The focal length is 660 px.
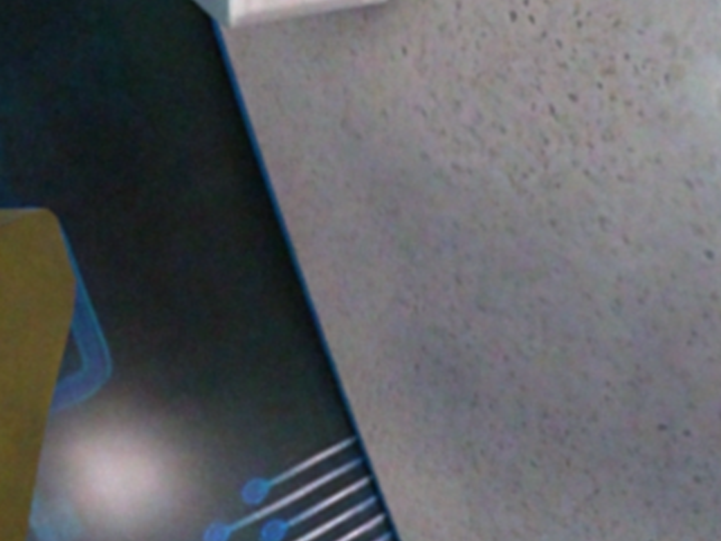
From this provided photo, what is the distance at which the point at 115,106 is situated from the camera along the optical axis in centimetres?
41.8

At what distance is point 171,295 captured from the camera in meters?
0.436

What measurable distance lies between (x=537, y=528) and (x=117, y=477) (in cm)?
26.8

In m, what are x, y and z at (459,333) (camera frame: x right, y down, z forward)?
(0.050, 0.032, 0.331)

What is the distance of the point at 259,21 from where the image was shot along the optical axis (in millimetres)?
246

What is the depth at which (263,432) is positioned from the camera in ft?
1.531

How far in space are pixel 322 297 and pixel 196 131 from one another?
0.146 meters

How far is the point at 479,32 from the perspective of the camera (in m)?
0.244

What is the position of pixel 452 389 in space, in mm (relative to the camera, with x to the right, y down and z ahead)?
(50, 65, 356)

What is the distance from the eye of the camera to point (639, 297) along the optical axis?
22.9cm

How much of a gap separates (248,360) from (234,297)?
4.6 centimetres

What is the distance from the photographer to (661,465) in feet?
0.811

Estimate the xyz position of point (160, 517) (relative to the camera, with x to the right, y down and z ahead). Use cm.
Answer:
(-13.6, 17.5, 42.6)

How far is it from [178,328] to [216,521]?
0.143 meters

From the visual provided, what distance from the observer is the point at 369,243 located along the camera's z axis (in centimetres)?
37.1

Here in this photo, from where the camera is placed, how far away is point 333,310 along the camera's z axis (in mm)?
440

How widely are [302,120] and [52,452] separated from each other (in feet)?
0.881
